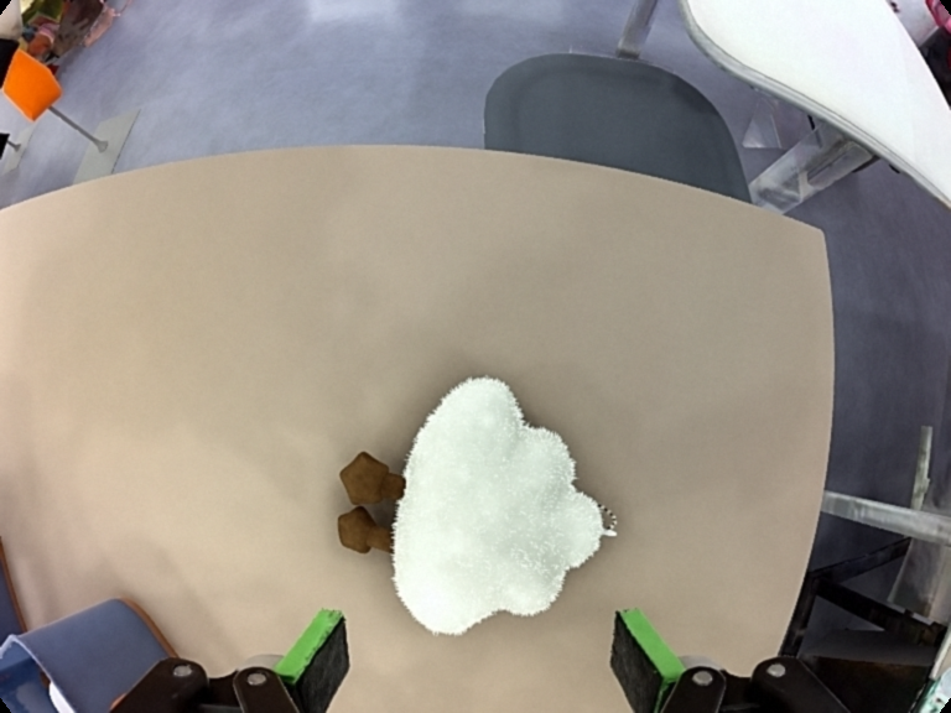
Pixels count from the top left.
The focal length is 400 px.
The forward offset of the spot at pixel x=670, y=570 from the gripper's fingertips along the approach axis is 5.1 centimeters.
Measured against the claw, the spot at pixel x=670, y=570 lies right.
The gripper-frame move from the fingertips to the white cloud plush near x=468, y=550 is 0.4 centimeters left, 2.7 centimeters up and 1.0 centimeters forward.
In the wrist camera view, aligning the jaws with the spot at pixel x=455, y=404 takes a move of 0.9 centimeters left and 7.9 centimeters up.
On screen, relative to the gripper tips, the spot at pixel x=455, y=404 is higher.
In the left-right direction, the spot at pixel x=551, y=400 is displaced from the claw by 3.2 centimeters right.
